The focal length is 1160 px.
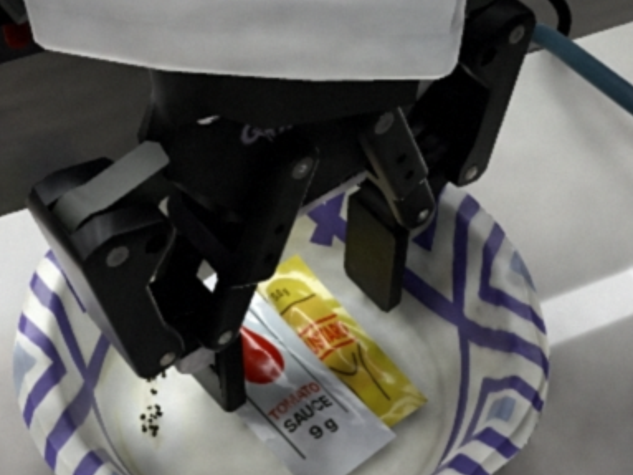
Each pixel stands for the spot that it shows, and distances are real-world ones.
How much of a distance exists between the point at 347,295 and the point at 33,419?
11.7cm

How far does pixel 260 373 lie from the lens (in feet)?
1.154

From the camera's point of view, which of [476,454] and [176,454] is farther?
[176,454]

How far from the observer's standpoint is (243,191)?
0.275 meters

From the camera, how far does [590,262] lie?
39.3 cm

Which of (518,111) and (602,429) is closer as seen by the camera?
(602,429)

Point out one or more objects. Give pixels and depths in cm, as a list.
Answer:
- yellow sauce packet [311,300]: 37.3 cm

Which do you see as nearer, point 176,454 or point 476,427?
point 476,427

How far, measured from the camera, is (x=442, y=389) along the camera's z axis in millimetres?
353

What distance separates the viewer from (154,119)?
0.260m

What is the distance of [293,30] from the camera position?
156 millimetres

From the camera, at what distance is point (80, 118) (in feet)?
5.559

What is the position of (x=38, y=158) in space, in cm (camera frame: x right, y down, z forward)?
(-39.6, -11.3, 163.8)

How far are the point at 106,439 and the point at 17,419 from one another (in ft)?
0.129

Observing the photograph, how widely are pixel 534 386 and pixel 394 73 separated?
0.557ft

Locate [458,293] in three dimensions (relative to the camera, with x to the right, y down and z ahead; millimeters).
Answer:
(43, 17, 355)

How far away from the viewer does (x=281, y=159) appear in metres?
0.268
